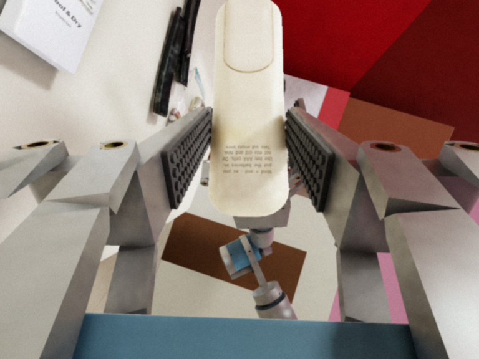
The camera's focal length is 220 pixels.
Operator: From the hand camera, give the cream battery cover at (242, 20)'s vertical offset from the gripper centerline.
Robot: Up: 5.6 cm
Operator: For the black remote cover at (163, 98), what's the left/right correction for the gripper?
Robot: Left: 14.1 cm
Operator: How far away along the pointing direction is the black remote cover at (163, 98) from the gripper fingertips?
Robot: 25.1 cm
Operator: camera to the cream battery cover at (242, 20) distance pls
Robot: 13.4 cm
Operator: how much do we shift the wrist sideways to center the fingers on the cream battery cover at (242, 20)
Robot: Left: 0.4 cm
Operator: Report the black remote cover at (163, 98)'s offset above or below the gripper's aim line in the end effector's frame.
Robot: Down: 1.7 cm
